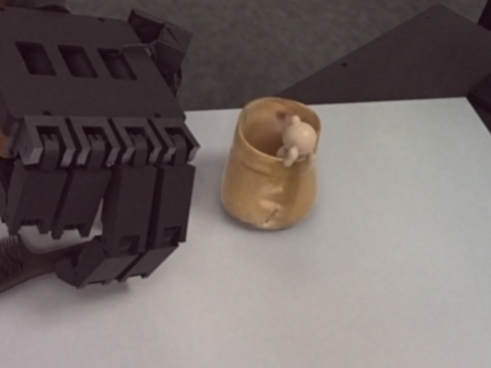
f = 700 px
Question: Width of the tan holder please. Tell me briefly.
Answer: Best guess: 73 millimetres.

Question: how long is the thing, the tan holder
Tell me briefly.
Answer: I make the tan holder about 109 millimetres.

Question: Please compute the straight-line distance between the dark brown comb at column 33, row 270 and the tan holder at column 261, row 170. Tell me briefly.
Answer: Best guess: 188 millimetres.

